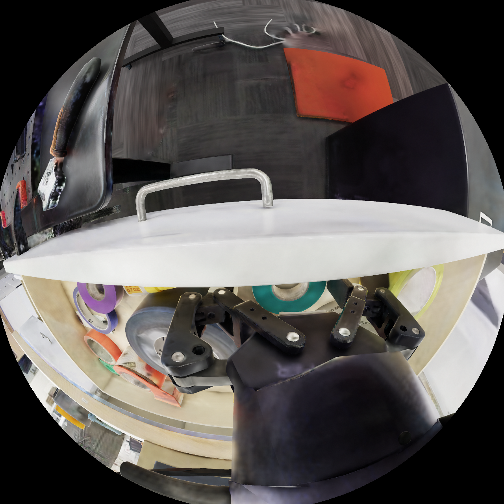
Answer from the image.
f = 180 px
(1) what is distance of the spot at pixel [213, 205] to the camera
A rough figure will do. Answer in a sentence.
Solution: The depth is 0.17 metres.
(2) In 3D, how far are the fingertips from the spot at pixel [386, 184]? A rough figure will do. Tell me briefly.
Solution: Something like 0.41 metres.
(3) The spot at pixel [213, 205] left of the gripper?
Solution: yes
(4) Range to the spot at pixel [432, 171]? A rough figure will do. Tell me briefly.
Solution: Estimated at 0.19 metres.
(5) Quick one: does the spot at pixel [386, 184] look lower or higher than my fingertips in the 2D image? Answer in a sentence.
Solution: The spot at pixel [386, 184] is higher in the 2D image.
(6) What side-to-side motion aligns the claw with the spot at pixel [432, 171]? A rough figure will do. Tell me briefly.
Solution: For the spot at pixel [432, 171]: 0.32 metres to the right.
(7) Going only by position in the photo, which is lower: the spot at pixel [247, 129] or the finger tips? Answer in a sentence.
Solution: The finger tips are lower in the photo.
